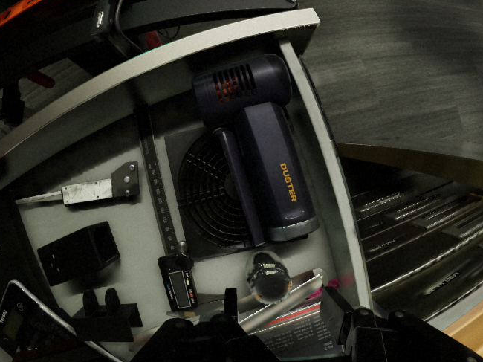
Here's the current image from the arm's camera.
is the drawer at (371, 244) left of the jaws
Yes or no?

No.

Does the ray from the fingers go within 1in of the short cylinder at (278, 286)? Yes or no?

Yes.

The point at (238, 267), left of the hand or right of it?

Left.

